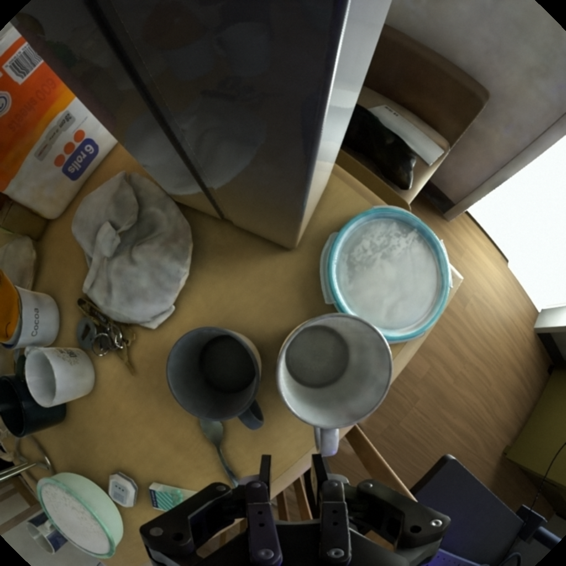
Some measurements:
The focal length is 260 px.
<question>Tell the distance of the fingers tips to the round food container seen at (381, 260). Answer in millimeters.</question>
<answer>My estimate: 236 mm.</answer>
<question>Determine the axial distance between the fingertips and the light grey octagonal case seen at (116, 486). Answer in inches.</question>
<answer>4.4 in forward.</answer>
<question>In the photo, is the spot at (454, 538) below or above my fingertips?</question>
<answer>In the photo, the spot at (454, 538) is below the fingertips.</answer>
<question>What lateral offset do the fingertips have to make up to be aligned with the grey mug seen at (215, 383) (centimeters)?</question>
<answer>That's 8.7 cm to the left.</answer>
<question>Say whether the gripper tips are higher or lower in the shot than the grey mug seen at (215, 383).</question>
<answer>The gripper tips are lower in the shot.</answer>
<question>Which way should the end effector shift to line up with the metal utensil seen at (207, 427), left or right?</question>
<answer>I'd say left.</answer>
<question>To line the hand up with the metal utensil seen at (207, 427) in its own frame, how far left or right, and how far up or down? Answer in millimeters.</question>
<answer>Shift 100 mm to the left and 30 mm down.</answer>
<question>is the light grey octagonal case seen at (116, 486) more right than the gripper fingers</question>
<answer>no</answer>
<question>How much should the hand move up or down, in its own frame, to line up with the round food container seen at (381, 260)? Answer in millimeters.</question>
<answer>The gripper's vertical error to the round food container seen at (381, 260), expressed in its own frame, is 176 mm up.</answer>
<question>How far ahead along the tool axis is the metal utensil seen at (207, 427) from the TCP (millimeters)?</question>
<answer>Something like 132 mm.</answer>
